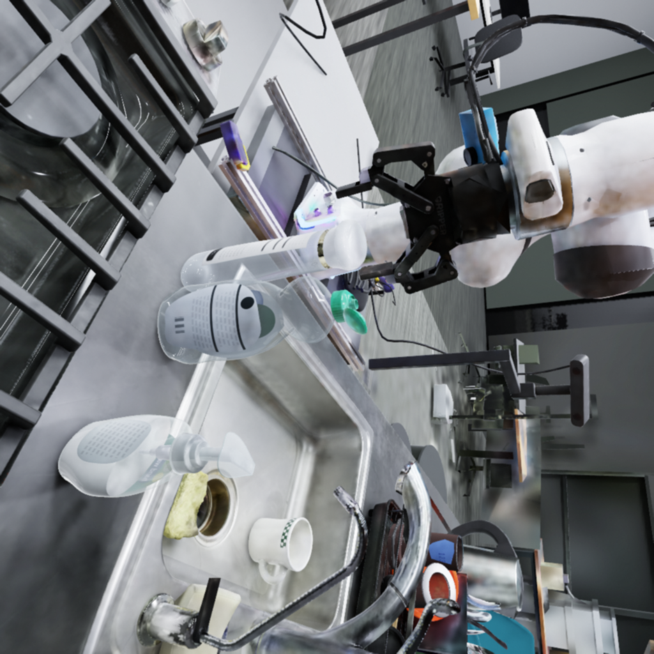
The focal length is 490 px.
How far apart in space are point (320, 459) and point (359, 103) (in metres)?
1.095

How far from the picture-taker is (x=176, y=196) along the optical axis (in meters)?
0.584

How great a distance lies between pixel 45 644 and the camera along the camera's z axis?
396 millimetres

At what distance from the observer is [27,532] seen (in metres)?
0.392

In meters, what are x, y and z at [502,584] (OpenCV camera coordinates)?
(0.420, 0.613, 1.164)

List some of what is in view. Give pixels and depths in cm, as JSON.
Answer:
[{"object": "white cup", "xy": [280, 550], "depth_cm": 81.0}, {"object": "large chrome faucet", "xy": [361, 637], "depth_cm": 59.0}, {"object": "small thin faucet", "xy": [205, 638], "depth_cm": 45.4}, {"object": "hand soap bottle", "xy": [169, 448], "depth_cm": 37.9}, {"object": "clear dish soap bottle", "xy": [235, 313], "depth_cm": 48.4}]

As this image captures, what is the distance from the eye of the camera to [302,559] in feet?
2.803

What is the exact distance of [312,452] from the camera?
3.425ft

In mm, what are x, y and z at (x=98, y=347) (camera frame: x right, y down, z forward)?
(-219, 19, 467)

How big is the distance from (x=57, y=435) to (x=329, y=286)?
2.517ft

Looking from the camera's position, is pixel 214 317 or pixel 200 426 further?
pixel 200 426

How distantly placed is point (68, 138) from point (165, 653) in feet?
1.583

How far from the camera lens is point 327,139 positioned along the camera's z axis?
127.1 cm

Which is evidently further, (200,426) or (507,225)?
(200,426)

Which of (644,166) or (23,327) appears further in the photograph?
(644,166)

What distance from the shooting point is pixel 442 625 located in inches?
39.66

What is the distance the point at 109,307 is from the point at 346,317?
0.238 meters

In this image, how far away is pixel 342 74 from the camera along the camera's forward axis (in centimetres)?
140.5
